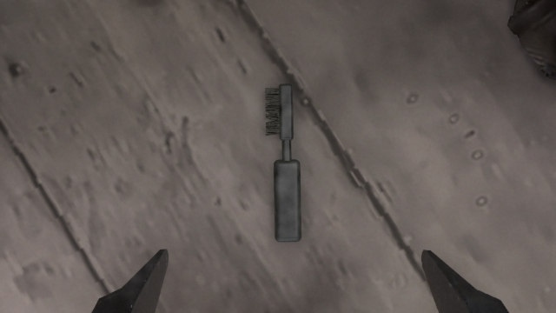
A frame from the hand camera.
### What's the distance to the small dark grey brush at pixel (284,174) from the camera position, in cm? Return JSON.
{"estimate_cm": 25.0}

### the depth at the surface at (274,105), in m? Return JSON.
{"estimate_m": 0.251}

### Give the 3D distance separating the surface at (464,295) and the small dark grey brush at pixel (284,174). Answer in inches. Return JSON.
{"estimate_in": 5.5}

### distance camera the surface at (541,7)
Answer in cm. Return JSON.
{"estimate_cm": 25.3}

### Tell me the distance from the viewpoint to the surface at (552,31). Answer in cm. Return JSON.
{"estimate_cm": 25.3}

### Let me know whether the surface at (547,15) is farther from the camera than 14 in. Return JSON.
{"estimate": false}

